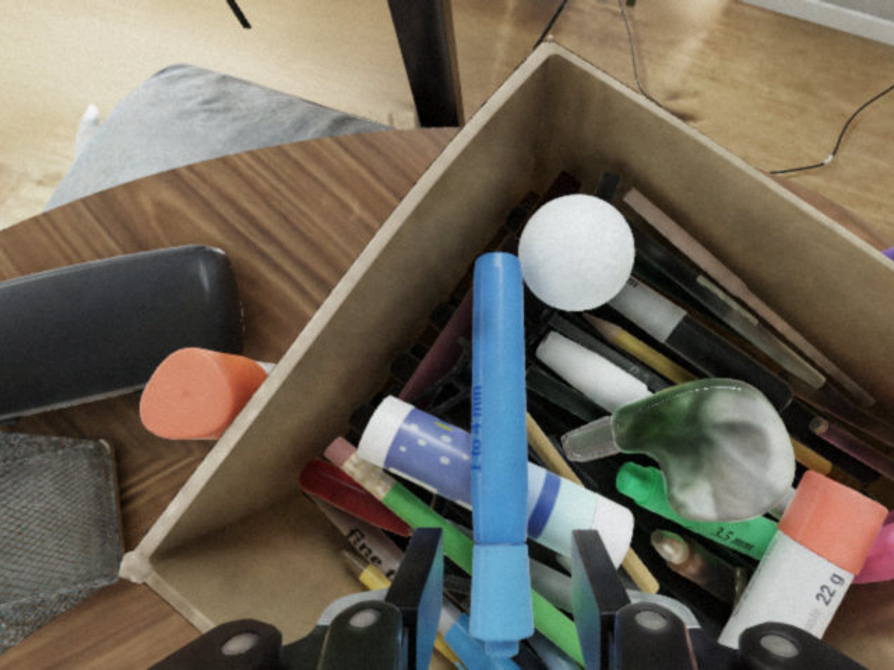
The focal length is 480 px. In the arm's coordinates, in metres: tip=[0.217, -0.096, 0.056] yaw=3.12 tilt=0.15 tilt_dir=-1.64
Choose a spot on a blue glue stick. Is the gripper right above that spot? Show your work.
Blue glue stick: at (408, 430)
Going straight down, the gripper lands at: (506, 556)
Offset right in the picture ≈ -0.033 m
Offset up in the picture ≈ 0.033 m
Picture right, in the arm's axes = (cos(yaw), sin(yaw)) = (cos(3.12), sin(3.12)) = (-1.000, 0.022)
Picture up, in the arm's axes = (-sin(yaw), cos(yaw)) = (-0.022, -1.000)
Move = offset right · picture right + offset up · picture up = -0.033 · (-1.000, 0.022) + 0.033 · (-0.022, -1.000) = (0.032, -0.034) m
New position = tip + move = (0.217, -0.096) + (0.032, -0.034) = (0.249, -0.130) m
Length of the move = √(0.032² + (-0.034)²) = 0.047 m
Lined up (within 0.02 m)? 0.047 ≥ 0.02, so no
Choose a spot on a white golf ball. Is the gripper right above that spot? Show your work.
White golf ball: at (562, 250)
Going straight down, the gripper lands at: (506, 556)
Offset right in the picture ≈ 0.018 m
Offset up in the picture ≈ 0.092 m
Picture right, in the arm's axes = (cos(yaw), sin(yaw)) = (cos(3.12), sin(3.12)) = (-1.000, 0.022)
Picture up, in the arm's axes = (-sin(yaw), cos(yaw)) = (-0.022, -1.000)
Move = offset right · picture right + offset up · picture up = 0.018 · (-1.000, 0.022) + 0.092 · (-0.022, -1.000) = (-0.020, -0.092) m
New position = tip + move = (0.217, -0.096) + (-0.020, -0.092) = (0.197, -0.188) m
Length of the move = √((-0.020)² + (-0.092)²) = 0.094 m
Lined up (within 0.02 m)? 0.094 ≥ 0.02, so no
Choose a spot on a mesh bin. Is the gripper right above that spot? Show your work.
Mesh bin: at (14, 566)
Going straight down, the gripper lands at: (506, 556)
Offset right in the picture ≈ -0.231 m
Offset up in the picture ≈ -0.035 m
Picture right, in the arm's axes = (cos(yaw), sin(yaw)) = (cos(3.12), sin(3.12)) = (-1.000, 0.022)
Picture up, in the arm's axes = (-sin(yaw), cos(yaw)) = (-0.022, -1.000)
Move = offset right · picture right + offset up · picture up = -0.231 · (-1.000, 0.022) + (-0.035) · (-0.022, -1.000) = (0.232, 0.030) m
New position = tip + move = (0.217, -0.096) + (0.232, 0.030) = (0.449, -0.066) m
Length of the move = √(0.232² + 0.030²) = 0.234 m
Lined up (within 0.02 m)? 0.234 ≥ 0.02, so no
